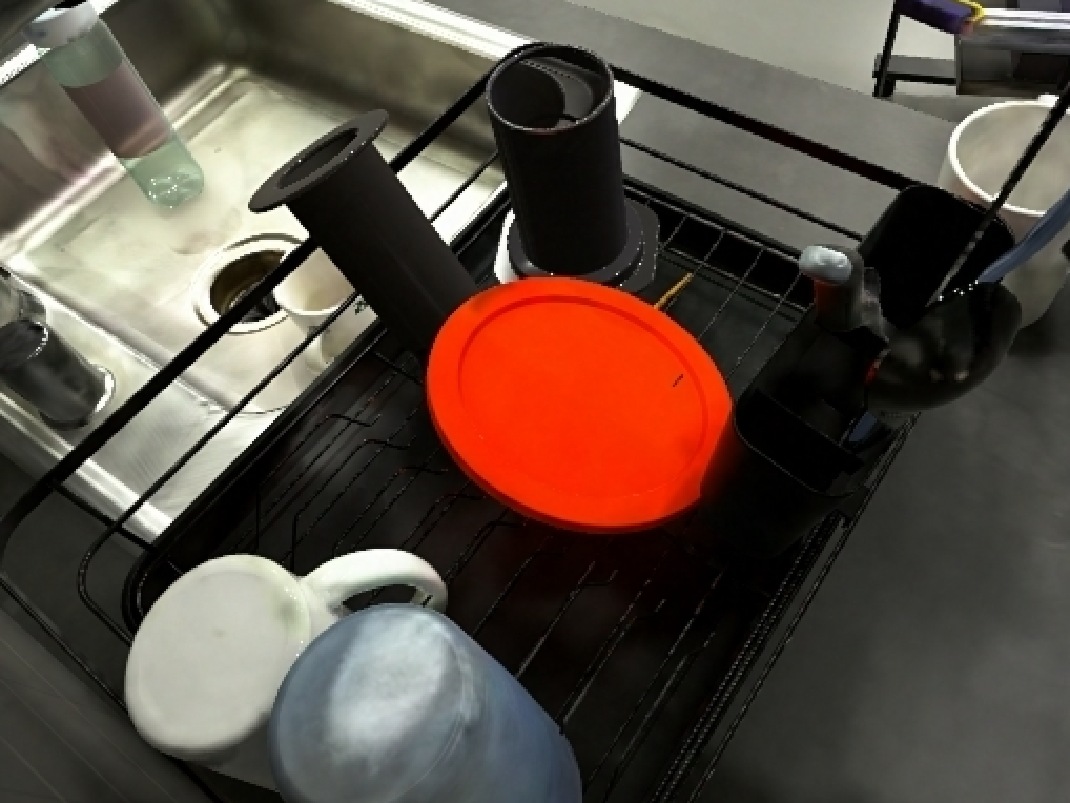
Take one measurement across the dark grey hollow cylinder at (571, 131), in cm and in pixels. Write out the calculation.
Physical size ≈ 12.5 cm
Edge pixels: (567, 44), (578, 279)
Apparent size = √((578 − 567)² + (279 − 44)²) = 235 px
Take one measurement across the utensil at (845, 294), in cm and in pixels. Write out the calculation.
Physical size ≈ 1.9 cm
Edge pixels: (816, 305), (863, 288)
Apparent size = √((863 − 816)² + (305 − 288)²) = 50 px
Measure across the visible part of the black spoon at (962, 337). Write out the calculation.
Physical size ≈ 5.4 cm
Edge pixels: (868, 409), (1017, 297)
Apparent size = √((1017 − 868)² + (409 − 297)²) = 186 px
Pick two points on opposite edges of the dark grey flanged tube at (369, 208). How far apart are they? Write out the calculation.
Physical size ≈ 11.4 cm
Edge pixels: (305, 149), (468, 300)
Apparent size = √((468 − 305)² + (300 − 149)²) = 222 px
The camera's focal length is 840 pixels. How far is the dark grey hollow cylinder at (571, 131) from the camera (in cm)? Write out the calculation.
Distance from the camera = focal length × physical size / apparent size = 840 × 12.5 / 235 = 44.7 cm
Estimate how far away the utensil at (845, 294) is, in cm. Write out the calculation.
Distance from the camera = focal length × physical size / apparent size = 840 × 1.9 / 50 = 31.9 cm
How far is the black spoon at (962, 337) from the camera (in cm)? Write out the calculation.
Distance from the camera = focal length × physical size / apparent size = 840 × 5.4 / 186 = 24.4 cm
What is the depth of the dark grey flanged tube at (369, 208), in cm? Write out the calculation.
Distance from the camera = focal length × physical size / apparent size = 840 × 11.4 / 222 = 43.1 cm
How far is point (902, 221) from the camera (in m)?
0.39
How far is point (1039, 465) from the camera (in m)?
0.46
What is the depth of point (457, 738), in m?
0.25
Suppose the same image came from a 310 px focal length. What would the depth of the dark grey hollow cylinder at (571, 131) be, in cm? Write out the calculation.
Distance from the camera = focal length × physical size / apparent size = 310 × 12.5 / 235 = 16.5 cm
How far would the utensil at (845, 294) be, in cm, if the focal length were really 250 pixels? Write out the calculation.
Distance from the camera = focal length × physical size / apparent size = 250 × 1.9 / 50 = 9.5 cm
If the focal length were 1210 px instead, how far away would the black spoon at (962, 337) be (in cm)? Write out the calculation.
Distance from the camera = focal length × physical size / apparent size = 1210 × 5.4 / 186 = 35.1 cm
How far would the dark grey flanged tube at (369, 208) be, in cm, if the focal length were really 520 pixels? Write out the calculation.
Distance from the camera = focal length × physical size / apparent size = 520 × 11.4 / 222 = 26.7 cm
